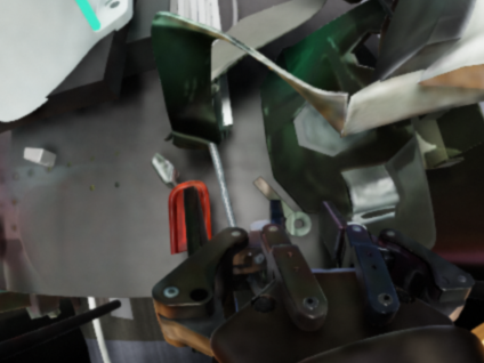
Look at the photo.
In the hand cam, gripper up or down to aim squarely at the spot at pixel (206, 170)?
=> Up.
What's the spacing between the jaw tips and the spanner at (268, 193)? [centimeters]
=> Roughly 2.7cm.
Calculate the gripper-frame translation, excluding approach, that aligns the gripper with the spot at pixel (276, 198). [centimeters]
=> 1.4cm left, 0.5cm up.
